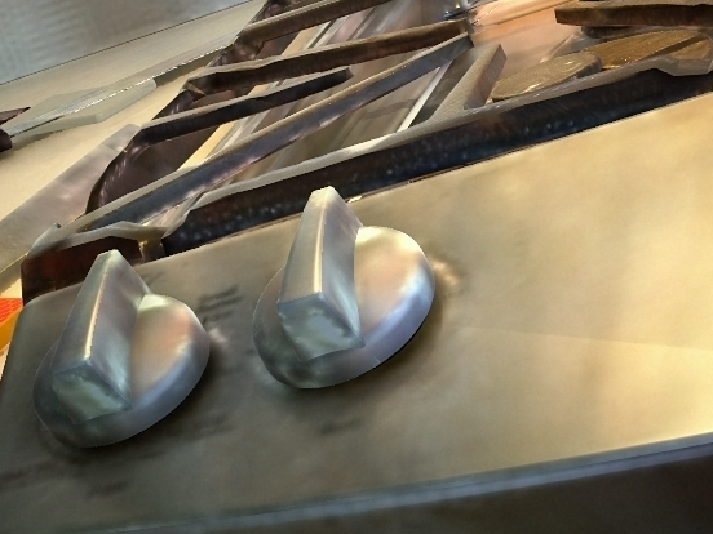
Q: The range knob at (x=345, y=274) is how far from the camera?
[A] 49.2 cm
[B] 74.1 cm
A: B
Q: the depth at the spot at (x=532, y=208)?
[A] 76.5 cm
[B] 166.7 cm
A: A
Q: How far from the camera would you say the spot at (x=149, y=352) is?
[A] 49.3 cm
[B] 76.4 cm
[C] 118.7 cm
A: B
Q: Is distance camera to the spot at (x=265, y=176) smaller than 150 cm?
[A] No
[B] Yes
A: B
